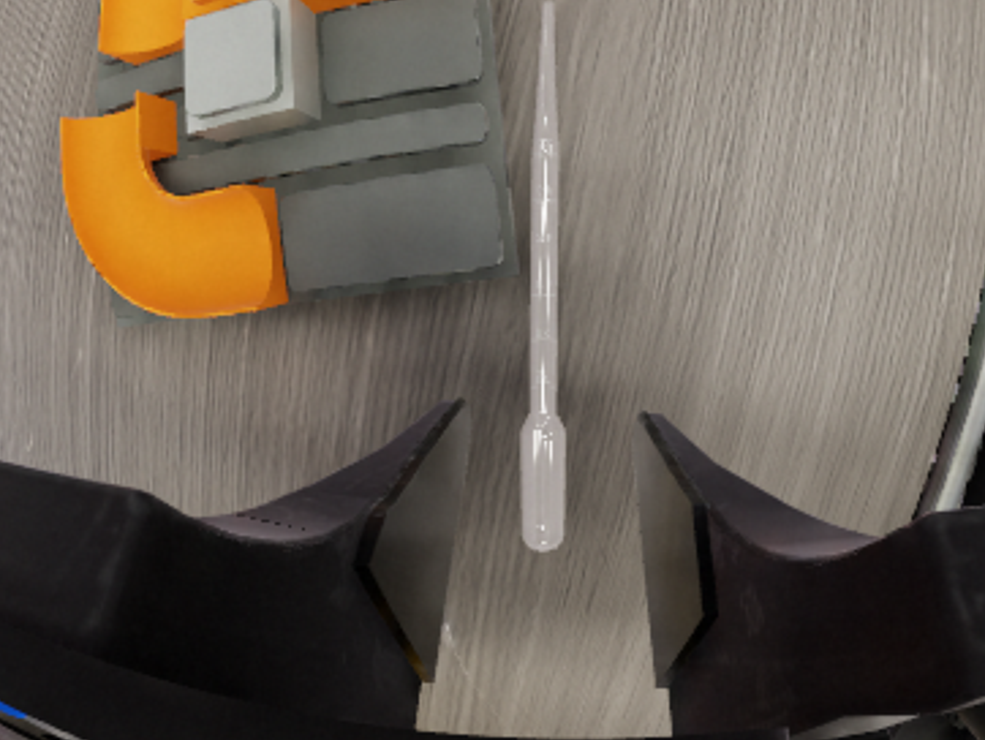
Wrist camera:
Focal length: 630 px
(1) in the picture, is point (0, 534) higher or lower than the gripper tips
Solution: lower
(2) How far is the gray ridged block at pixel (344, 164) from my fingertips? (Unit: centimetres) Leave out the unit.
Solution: 8.2
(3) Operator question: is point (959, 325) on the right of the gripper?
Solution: yes
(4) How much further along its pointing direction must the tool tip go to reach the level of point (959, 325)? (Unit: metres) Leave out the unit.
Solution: 0.036
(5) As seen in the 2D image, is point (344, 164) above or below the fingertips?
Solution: above
